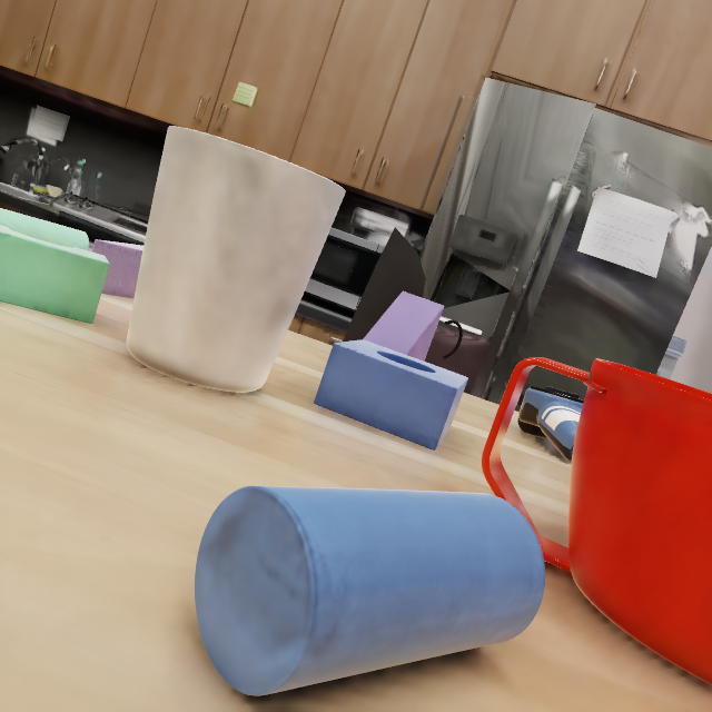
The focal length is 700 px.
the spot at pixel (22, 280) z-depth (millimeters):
391
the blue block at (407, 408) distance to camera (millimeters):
388
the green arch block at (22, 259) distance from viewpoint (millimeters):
388
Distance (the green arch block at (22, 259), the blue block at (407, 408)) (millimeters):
230
